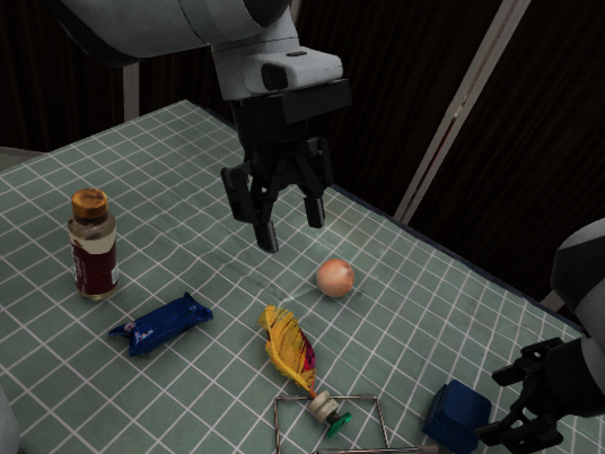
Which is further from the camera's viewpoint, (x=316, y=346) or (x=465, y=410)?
(x=316, y=346)

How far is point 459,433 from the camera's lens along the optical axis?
0.582 m

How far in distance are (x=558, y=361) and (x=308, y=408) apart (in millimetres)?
301

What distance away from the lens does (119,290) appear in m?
0.666

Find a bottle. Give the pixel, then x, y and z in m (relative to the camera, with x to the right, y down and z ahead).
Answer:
[103,268], at (-0.265, 0.055, 0.605)

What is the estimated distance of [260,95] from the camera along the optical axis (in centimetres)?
42.7

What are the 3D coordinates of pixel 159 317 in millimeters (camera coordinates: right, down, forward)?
(-193, 123, 613)

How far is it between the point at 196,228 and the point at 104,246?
0.224 metres

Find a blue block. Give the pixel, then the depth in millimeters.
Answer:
[449,420], 580 millimeters

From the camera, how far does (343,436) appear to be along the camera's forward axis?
588mm

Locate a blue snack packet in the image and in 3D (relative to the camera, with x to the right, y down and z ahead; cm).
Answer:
(172,325), at (-17.7, 13.4, 61.5)

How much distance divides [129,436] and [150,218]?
36.5 centimetres

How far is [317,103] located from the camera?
41.5cm

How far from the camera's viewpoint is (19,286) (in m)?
0.635

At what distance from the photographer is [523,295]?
34.33 inches

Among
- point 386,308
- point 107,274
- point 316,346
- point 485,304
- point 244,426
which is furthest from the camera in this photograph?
point 485,304

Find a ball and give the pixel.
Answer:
[332,281]

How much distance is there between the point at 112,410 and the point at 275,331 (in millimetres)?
219

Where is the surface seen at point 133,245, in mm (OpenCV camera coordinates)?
(-273, 30, 733)

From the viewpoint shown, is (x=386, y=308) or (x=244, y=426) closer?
(x=244, y=426)

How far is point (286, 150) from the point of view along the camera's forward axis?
0.483 meters
